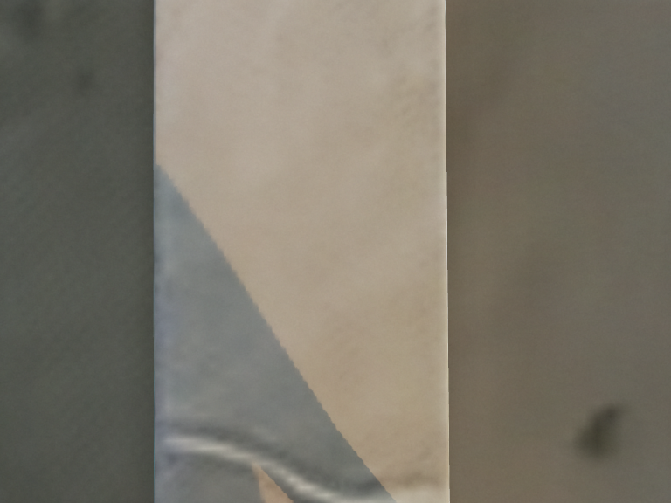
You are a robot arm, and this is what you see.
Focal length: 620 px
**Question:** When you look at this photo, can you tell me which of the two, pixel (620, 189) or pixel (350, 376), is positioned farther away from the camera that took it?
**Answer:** Pixel (620, 189).

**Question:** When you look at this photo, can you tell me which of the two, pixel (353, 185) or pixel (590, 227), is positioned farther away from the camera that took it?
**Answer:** Pixel (590, 227).

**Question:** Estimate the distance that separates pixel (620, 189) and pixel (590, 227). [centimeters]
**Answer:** 1.1 cm.

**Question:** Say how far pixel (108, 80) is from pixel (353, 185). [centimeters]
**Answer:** 8.4 cm.

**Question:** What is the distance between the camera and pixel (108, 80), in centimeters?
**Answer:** 14.1 cm.

